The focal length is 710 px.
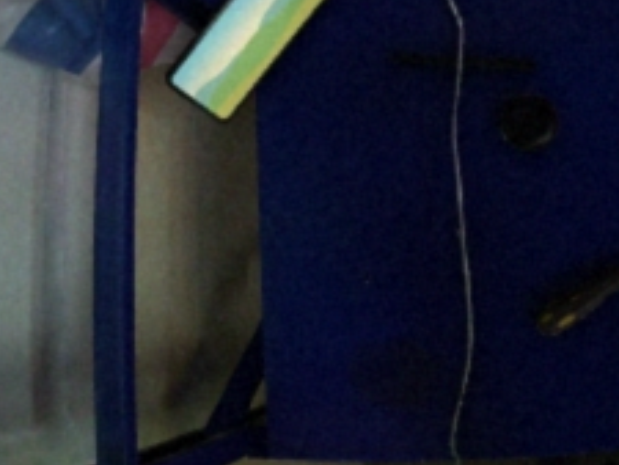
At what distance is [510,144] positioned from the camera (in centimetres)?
54.6

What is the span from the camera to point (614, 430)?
504mm

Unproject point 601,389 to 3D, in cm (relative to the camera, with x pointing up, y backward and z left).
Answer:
(-12.6, -51.0, -22.2)

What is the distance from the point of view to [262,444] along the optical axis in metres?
0.589

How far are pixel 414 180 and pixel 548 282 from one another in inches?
5.34

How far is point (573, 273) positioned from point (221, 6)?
355 millimetres

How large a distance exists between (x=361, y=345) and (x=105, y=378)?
0.216 meters

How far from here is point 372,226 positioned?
57.6 cm

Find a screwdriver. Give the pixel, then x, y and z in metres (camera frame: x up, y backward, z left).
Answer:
[592, 290], at (-0.047, -0.500, -0.209)

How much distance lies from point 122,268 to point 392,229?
227mm

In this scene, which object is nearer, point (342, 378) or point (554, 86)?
point (554, 86)

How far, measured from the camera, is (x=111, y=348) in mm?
438

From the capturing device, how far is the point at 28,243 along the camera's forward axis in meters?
0.480

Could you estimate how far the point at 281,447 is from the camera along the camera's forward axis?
584mm

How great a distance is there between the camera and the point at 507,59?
21.50 inches

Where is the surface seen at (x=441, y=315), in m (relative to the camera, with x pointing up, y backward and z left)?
(-0.066, -0.553, -0.103)
